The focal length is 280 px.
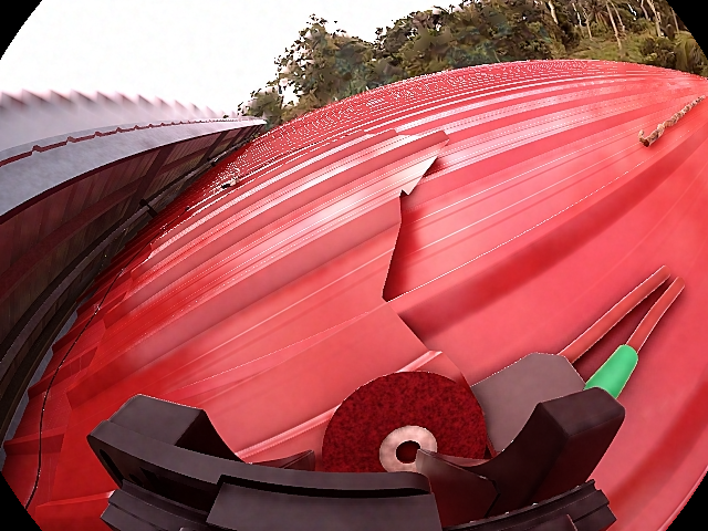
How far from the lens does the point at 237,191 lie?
3.338ft

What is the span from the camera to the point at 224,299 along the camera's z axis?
0.353 meters

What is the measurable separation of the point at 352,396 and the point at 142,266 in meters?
0.913

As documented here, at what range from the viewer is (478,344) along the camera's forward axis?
0.734ft

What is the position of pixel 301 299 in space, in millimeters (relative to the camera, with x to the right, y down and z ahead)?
(-61, 39, 324)

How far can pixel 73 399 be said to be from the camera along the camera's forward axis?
29.3 centimetres

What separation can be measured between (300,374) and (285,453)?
0.285ft

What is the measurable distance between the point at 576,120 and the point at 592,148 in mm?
316

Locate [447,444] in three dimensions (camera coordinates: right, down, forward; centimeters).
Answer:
(5.8, 11.0, 14.3)

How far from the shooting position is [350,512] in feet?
0.084

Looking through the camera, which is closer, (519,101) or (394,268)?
(394,268)

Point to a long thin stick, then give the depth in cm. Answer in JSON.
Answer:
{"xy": [646, 144], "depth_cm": 35.3}

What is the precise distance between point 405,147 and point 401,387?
61.2 centimetres

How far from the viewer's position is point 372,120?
63.06 inches

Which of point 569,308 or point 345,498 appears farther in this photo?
point 569,308

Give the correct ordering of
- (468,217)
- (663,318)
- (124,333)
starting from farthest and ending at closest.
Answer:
(124,333), (468,217), (663,318)

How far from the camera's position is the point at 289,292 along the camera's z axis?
0.343 metres

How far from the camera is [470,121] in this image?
877mm
